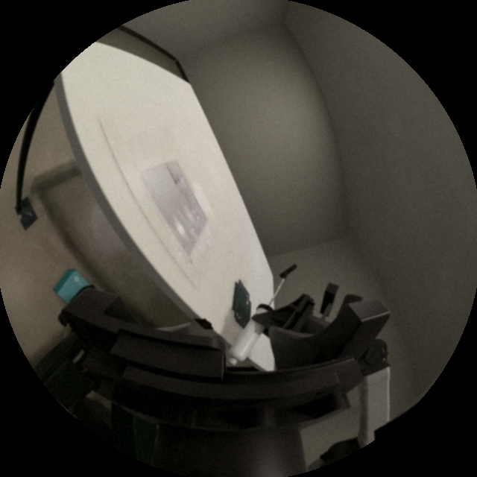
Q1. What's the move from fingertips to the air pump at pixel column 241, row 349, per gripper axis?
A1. right by 0.5 inches / down by 6.1 inches / forward by 2.9 inches

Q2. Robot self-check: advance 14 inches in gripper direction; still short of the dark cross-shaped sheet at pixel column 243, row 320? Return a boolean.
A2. false

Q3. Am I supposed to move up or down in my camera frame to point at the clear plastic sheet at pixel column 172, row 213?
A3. up

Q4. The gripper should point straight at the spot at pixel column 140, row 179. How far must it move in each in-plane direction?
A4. left by 6.0 inches / up by 5.6 inches

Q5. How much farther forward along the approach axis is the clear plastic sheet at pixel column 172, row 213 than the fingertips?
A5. 7.6 inches

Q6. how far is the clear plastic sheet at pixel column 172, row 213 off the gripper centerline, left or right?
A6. left by 4.6 inches

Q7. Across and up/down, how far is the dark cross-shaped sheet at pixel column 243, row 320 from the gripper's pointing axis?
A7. right by 1.0 inches / down by 10.6 inches

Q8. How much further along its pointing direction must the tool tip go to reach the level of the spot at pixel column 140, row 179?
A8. 5.7 inches

